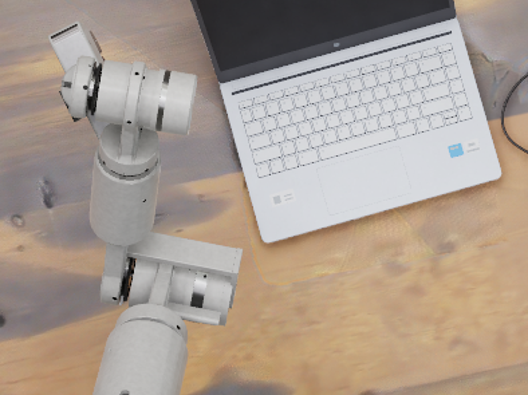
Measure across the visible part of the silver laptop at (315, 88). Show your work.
Real size ~ 32.0 cm
Opposite edges: (227, 113), (466, 46)
Apparent size = sqrt((466 - 227)**2 + (113 - 46)**2) = 248 px
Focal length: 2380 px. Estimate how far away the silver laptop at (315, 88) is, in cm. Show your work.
Depth = focal length * real size / apparent size = 2380 * 32.0 / 248 = 307.1 cm
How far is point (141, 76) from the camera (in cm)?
248.3
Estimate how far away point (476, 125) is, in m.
3.06
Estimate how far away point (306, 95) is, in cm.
306.8
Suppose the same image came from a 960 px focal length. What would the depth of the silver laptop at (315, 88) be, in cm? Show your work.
Depth = focal length * real size / apparent size = 960 * 32.0 / 248 = 123.9 cm
